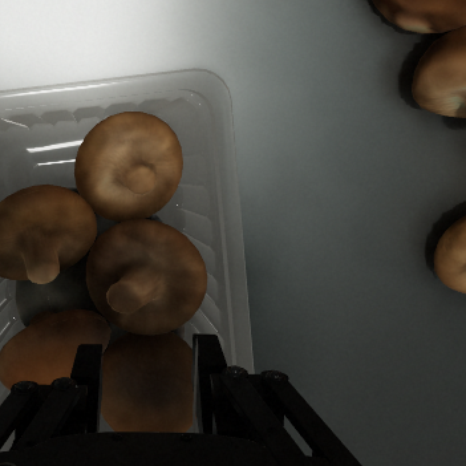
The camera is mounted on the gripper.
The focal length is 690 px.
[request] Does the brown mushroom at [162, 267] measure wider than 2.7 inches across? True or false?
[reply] False.
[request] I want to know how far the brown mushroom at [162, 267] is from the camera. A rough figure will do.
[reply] Depth: 28 centimeters.
